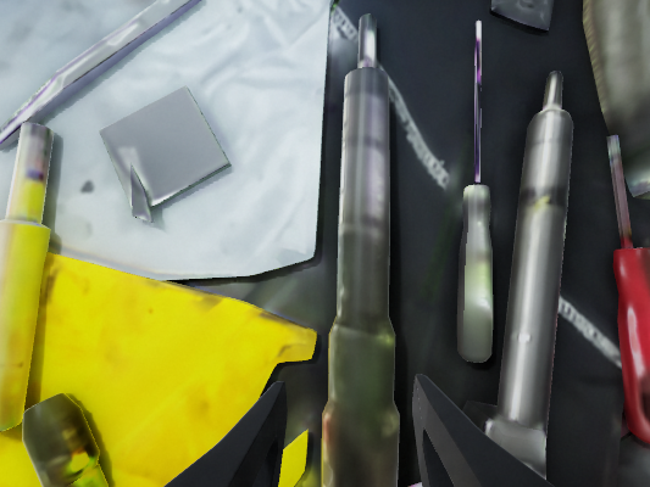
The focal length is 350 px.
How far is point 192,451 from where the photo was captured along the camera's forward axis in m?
0.142

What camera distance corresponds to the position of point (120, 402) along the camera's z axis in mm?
145

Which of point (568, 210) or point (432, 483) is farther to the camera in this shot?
point (568, 210)

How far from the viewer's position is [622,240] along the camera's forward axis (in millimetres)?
139

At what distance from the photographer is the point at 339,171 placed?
0.495 ft

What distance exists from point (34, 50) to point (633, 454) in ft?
1.003

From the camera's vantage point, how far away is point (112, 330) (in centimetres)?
14.6

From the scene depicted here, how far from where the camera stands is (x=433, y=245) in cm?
14.6

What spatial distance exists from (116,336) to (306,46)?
143mm

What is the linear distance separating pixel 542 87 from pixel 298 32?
0.356ft

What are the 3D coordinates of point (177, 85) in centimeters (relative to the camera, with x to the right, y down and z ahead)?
(-6.2, -6.7, 15.3)

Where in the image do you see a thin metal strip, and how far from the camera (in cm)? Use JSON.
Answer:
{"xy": [143, 21], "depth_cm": 15.2}

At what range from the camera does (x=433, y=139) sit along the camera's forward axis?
14.9 cm

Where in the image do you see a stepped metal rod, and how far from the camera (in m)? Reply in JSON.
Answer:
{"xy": [356, 371], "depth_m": 0.123}

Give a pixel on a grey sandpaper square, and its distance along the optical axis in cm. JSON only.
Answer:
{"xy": [178, 157], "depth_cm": 14.7}

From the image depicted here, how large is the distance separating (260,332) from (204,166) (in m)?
0.071

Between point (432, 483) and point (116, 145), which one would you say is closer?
point (432, 483)

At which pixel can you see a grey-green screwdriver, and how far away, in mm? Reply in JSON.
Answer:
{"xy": [473, 253], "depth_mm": 134}

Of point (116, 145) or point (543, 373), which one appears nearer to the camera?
point (543, 373)

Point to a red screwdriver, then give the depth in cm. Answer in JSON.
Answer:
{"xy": [642, 320], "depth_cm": 12.9}

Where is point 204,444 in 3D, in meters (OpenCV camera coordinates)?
(-0.047, 0.079, 0.142)

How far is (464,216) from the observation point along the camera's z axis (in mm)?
141
